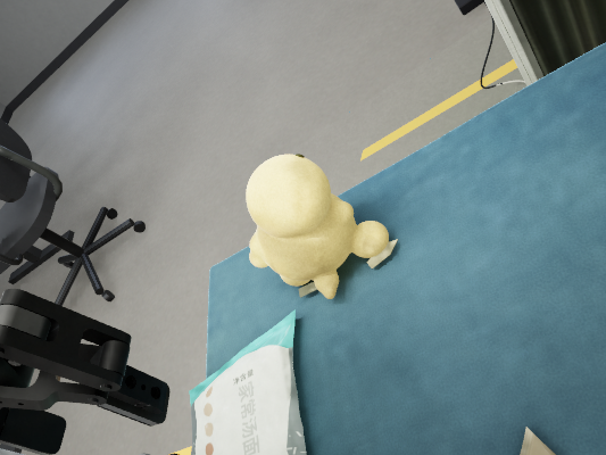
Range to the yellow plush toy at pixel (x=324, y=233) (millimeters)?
585
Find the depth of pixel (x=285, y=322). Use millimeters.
647
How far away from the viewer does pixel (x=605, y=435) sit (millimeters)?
410
